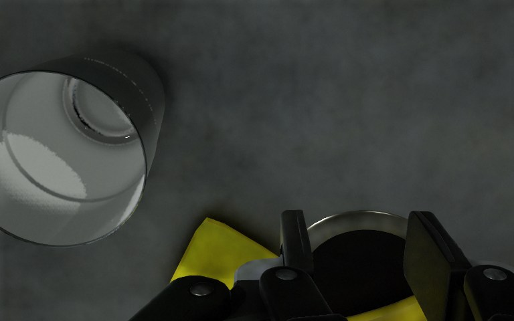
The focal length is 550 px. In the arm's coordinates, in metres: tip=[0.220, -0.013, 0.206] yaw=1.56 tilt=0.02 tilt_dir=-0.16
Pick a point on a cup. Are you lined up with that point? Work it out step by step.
Cup: pixel (113, 115)
Spot straight below the gripper: (307, 120)
Gap right in the picture ≈ -0.103 m
Gap up in the picture ≈ 0.002 m
Picture right, in the arm's axes = (cos(yaw), sin(yaw)) = (cos(1.56), sin(1.56)) = (0.011, 1.000)
Picture up, in the arm's axes = (-sin(yaw), cos(yaw)) = (-1.000, 0.011)
Move = gap right · picture right + gap up · picture up = -0.103 · (0.011, 1.000) + 0.002 · (-1.000, 0.011) = (-0.003, -0.103) m
New position = tip + move = (0.220, -0.013) + (-0.003, -0.103) = (0.217, -0.116) m
Distance to move = √((-0.003)² + (-0.103)²) = 0.103 m
Lined up (within 0.02 m)? 0.103 ≥ 0.02, so no
